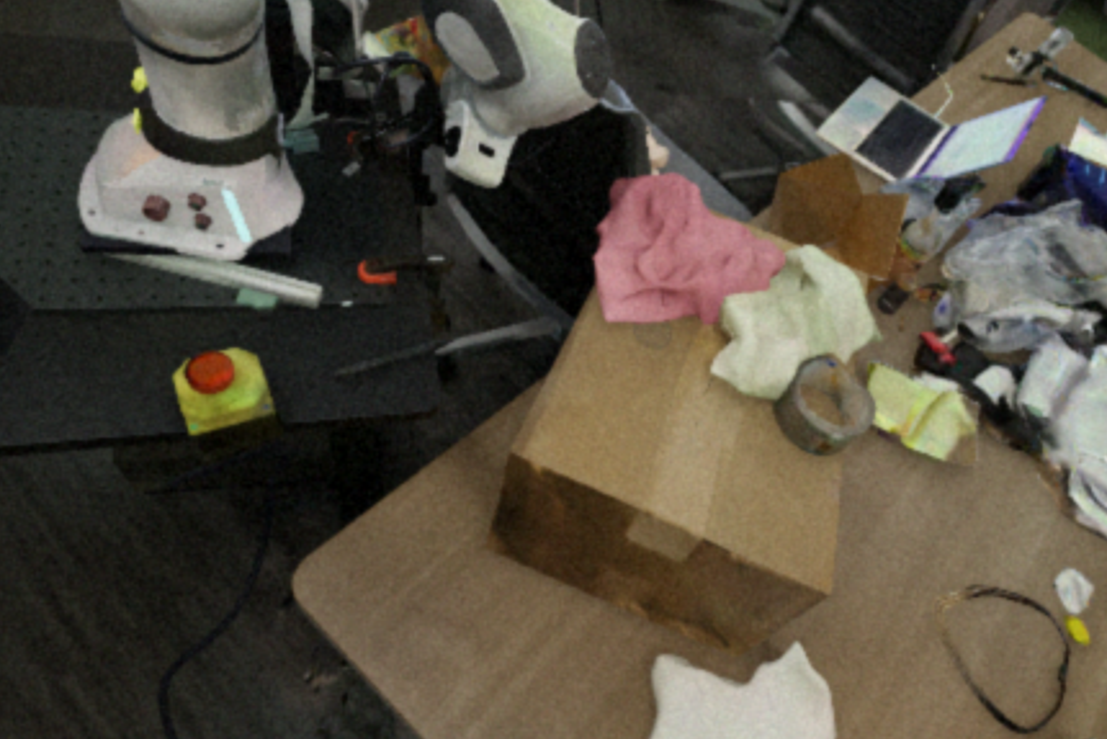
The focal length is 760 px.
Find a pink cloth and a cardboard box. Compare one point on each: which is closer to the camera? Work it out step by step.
Pink cloth: pixel (665, 266), depth ≈ 90.1 cm
Cardboard box: pixel (714, 547), depth ≈ 75.5 cm
Comparison: 75.5 < 90.1
Closer: cardboard box
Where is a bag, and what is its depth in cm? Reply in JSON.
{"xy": [1023, 299], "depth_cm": 134.0}
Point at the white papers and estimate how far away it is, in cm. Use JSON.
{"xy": [1097, 487], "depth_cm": 127.3}
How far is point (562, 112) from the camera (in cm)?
73.9
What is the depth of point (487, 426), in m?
1.043
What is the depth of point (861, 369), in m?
1.282
